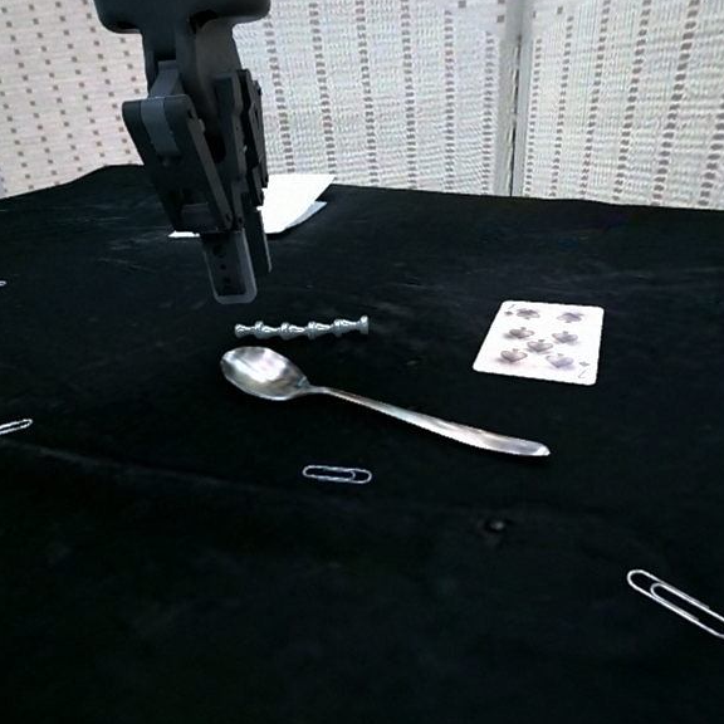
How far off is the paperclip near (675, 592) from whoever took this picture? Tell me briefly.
The paperclip near (675, 592) lies at roughly 153 mm from the camera.
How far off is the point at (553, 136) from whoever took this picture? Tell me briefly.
The point at (553, 136) lies at roughly 845 mm from the camera.
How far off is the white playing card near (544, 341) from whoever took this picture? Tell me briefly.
The white playing card near (544, 341) lies at roughly 285 mm from the camera.
